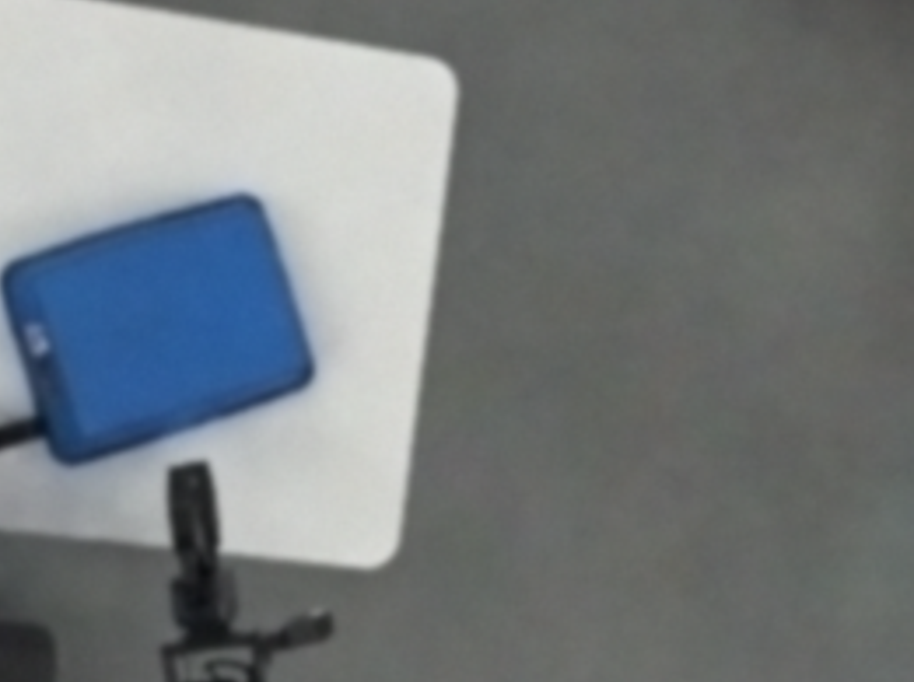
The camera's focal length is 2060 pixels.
<question>Please work out how wide the blue bin at column 124, row 341 is. (in feet) Number only.</question>
<answer>1.0</answer>
<question>Need depth of the blue bin at column 124, row 341 from the camera. (in feet) Number only.</question>
<answer>7.3</answer>
